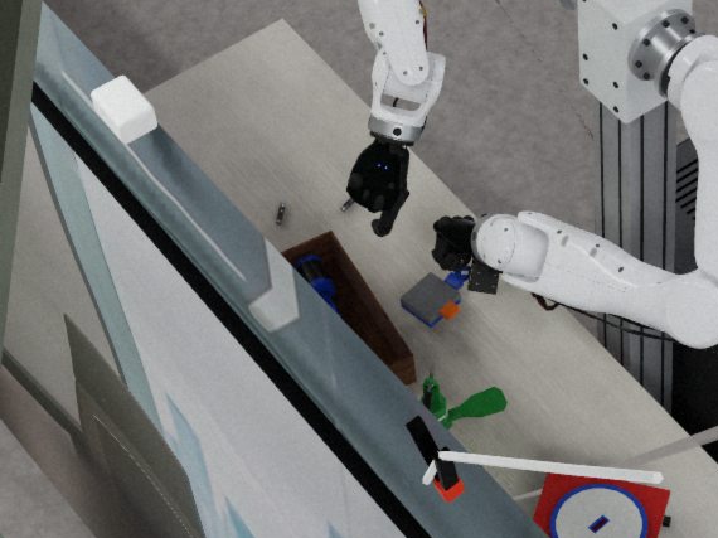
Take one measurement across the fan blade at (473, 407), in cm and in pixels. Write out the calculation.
Real size: about 8.2 cm
Edge pixels: (451, 417), (503, 396)
Size in pixels = sqrt((503 - 451)^2 + (417 - 396)^2) = 56 px
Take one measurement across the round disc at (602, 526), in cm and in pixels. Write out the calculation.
Real size: about 13.4 cm
Edge pixels: (550, 526), (647, 526)
Size in pixels = 647 - 550 = 97 px
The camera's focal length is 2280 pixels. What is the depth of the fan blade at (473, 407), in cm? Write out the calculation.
Distance = focal length * real size / size in pixels = 2280 * 8.2 / 56 = 333.9 cm
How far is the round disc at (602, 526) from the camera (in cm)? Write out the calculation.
Distance = focal length * real size / size in pixels = 2280 * 13.4 / 97 = 315.0 cm
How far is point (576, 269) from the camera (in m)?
3.213
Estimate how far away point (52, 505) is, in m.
4.278
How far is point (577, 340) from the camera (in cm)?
348.3
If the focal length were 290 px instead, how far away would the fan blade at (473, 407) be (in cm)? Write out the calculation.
Distance = focal length * real size / size in pixels = 290 * 8.2 / 56 = 42.5 cm
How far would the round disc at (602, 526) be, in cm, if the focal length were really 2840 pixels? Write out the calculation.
Distance = focal length * real size / size in pixels = 2840 * 13.4 / 97 = 392.3 cm
